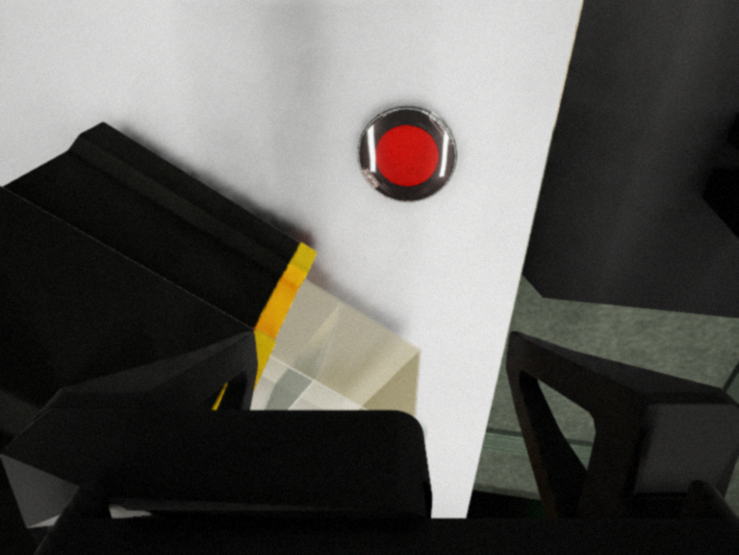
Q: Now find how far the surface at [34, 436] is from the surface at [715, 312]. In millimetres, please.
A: 1092 millimeters
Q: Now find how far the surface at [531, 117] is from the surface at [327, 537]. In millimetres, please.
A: 282 millimeters
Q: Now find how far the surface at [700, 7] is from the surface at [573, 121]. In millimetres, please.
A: 204 millimeters
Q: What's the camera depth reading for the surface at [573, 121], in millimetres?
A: 779 millimeters
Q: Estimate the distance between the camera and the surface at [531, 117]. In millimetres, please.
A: 297 millimeters
